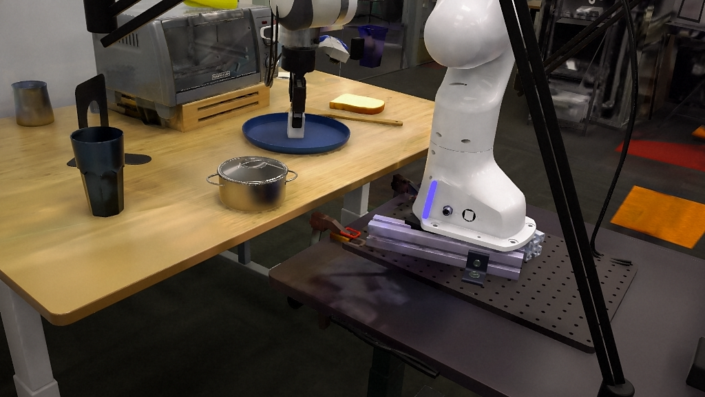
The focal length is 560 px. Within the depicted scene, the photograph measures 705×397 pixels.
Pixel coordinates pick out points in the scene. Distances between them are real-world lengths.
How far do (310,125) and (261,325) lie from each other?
2.889 feet

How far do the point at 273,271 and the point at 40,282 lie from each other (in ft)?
1.15

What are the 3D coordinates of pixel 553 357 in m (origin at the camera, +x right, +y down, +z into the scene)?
(0.284, 0.225, 0.795)

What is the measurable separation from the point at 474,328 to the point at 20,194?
77.5cm

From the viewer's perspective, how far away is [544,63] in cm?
131.0

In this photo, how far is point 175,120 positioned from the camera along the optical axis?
1.26 metres

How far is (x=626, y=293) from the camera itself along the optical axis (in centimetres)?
95.5

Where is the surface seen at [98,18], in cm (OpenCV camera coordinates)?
(-28.8, -20.3, 63.8)

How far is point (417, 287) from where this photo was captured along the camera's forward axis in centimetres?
93.5

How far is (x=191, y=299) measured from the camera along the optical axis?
2.06 m

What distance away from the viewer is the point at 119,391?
1.64m

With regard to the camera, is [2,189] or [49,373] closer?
[2,189]

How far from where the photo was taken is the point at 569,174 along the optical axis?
1.861 ft

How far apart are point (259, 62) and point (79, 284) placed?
2.755 feet

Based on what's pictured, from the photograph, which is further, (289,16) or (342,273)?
(289,16)

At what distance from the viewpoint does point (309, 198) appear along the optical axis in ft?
3.31

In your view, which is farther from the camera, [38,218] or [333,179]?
[333,179]
